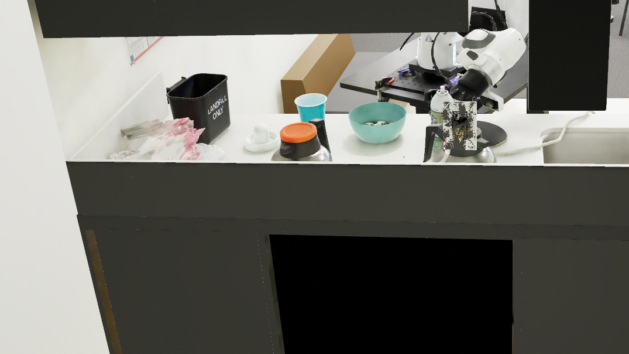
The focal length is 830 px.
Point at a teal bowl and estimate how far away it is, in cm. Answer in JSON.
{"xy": [378, 136], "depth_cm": 236.4}
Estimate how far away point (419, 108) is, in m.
2.91
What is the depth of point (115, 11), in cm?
187.3
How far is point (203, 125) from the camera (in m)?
2.40
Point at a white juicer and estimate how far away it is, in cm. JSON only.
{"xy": [263, 137], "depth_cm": 240.1}
